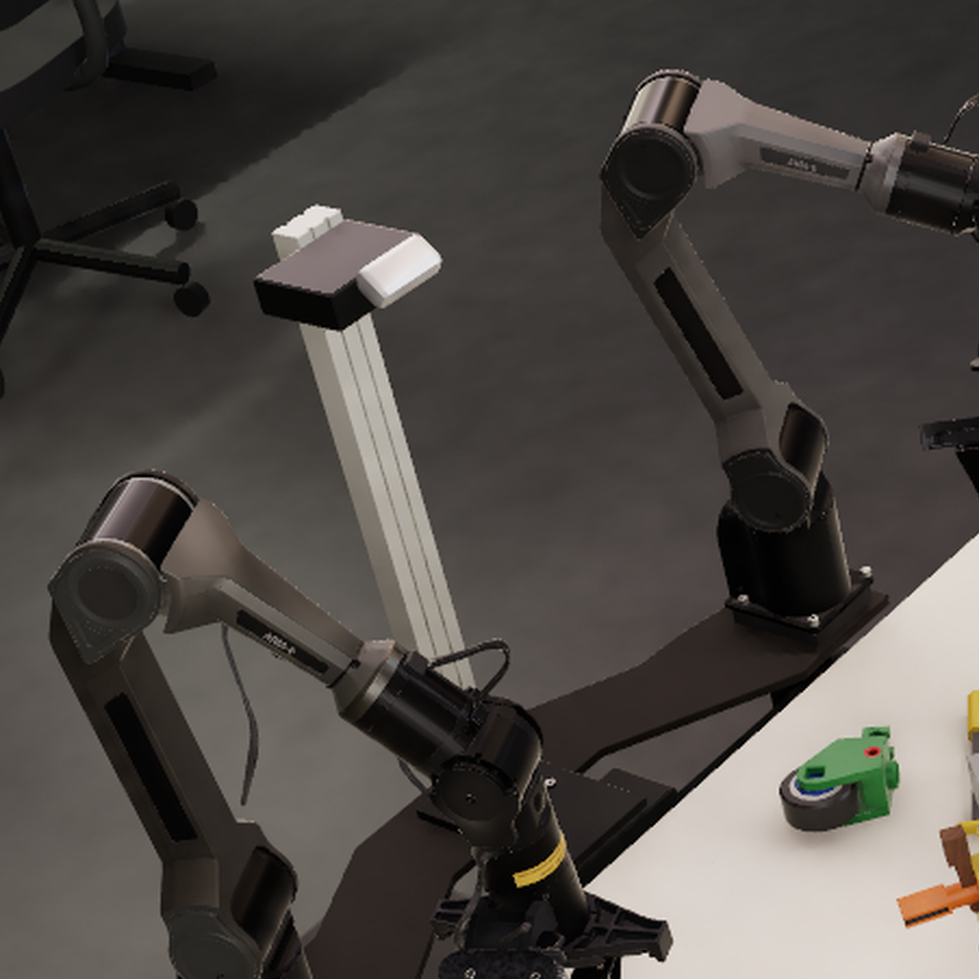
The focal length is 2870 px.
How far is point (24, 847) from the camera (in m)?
3.63
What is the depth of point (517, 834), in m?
1.77
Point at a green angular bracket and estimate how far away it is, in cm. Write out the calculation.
Location: (838, 763)
Endpoints: (803, 789), (898, 766)
Apparent size = sqrt((898 - 803)^2 + (789 - 766)^2) = 98 px
Physical size: about 7.2 cm
Distance = focal length * physical size / apparent size = 2870 * 7.2 / 98 = 210.9 cm
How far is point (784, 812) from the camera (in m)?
2.07
